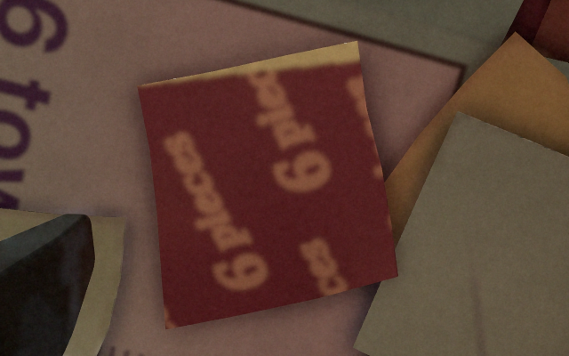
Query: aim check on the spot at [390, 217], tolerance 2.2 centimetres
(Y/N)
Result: N
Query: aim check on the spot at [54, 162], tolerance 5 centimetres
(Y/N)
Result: N
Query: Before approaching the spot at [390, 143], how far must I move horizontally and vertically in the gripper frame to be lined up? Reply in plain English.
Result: The sideways and vertical offset from the gripper's axis to the spot at [390, 143] is 2.3 centimetres to the right and 1.4 centimetres down.
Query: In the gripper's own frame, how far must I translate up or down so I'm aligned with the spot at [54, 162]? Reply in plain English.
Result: The TCP, moving up or down in the tool frame to center on the spot at [54, 162], needs to go 2.0 centimetres down.
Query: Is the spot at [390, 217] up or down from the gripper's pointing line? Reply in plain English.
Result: In the end effector's frame, the vertical direction toward the spot at [390, 217] is down.
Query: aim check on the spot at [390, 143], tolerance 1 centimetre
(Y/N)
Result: N
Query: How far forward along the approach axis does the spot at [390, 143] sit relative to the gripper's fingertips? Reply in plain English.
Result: The forward distance from the fingertips along the tool axis to the spot at [390, 143] is 9.2 centimetres.
